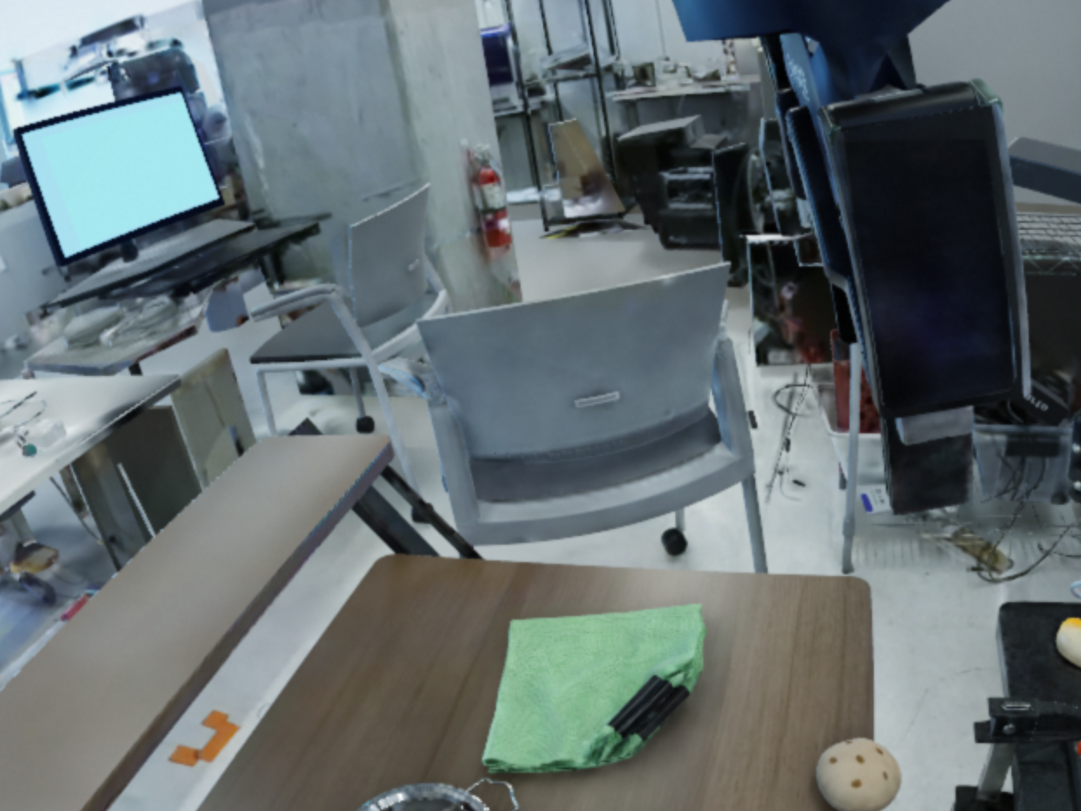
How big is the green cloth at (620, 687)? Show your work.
Real span ≈ 14.0 cm
Opposite edges: (497, 699), (695, 681)
Span in pixels = √((695 − 497)² + (699 − 681)²) = 199 px
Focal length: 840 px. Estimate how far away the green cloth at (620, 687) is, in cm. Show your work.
Distance = focal length × real span ÷ span in pixels = 840 × 14.0 ÷ 199 = 59.1 cm
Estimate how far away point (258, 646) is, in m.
1.84
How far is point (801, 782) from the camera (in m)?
0.49
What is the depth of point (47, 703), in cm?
46.8
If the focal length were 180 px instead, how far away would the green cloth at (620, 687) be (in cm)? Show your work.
Distance = focal length × real span ÷ span in pixels = 180 × 14.0 ÷ 199 = 12.7 cm
